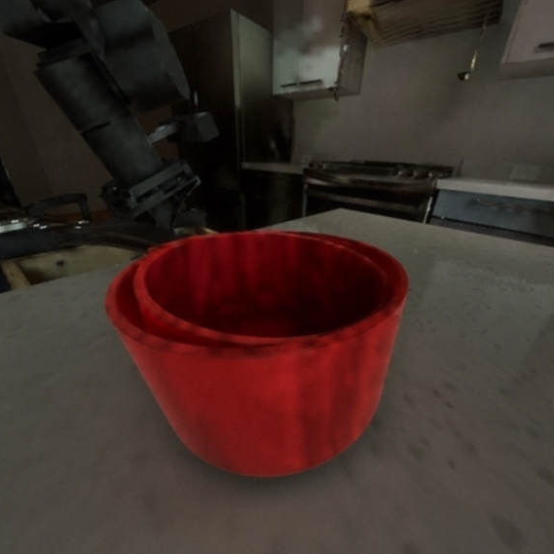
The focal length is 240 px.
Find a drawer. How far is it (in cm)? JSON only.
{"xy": [501, 215], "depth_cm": 108.0}
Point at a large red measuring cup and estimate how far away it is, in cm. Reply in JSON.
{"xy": [305, 426], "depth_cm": 4.3}
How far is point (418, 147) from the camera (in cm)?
171.5
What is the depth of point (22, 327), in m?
0.096
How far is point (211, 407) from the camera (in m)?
0.039
